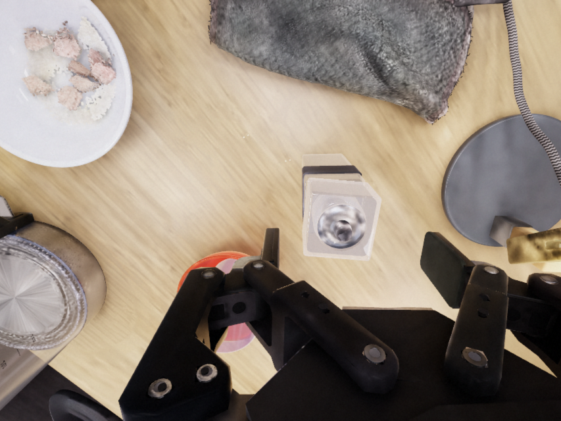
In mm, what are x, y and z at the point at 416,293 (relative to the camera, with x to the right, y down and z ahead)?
(174, 106, 382)

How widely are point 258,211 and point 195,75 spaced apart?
155mm

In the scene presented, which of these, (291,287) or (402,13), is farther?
(402,13)

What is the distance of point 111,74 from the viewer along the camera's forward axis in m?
0.300

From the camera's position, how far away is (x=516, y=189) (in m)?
0.321

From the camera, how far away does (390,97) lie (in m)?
0.297

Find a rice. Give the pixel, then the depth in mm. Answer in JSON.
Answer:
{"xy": [93, 43], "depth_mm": 290}

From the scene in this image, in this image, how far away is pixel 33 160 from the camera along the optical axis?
294mm

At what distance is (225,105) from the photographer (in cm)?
31.6

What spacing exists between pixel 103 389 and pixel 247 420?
20.07 inches

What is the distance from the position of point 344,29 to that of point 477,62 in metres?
0.140

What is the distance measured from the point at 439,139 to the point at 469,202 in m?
0.079

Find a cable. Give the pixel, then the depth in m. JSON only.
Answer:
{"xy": [551, 150], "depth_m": 0.242}

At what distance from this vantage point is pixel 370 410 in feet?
0.218

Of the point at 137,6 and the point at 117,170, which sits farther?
the point at 117,170

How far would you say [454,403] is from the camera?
6.7cm

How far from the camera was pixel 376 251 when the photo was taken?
0.364 metres

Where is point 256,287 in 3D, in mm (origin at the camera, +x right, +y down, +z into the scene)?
(-8, 28, 111)

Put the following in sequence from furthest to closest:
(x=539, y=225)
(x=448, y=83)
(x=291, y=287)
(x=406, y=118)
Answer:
(x=539, y=225)
(x=406, y=118)
(x=448, y=83)
(x=291, y=287)
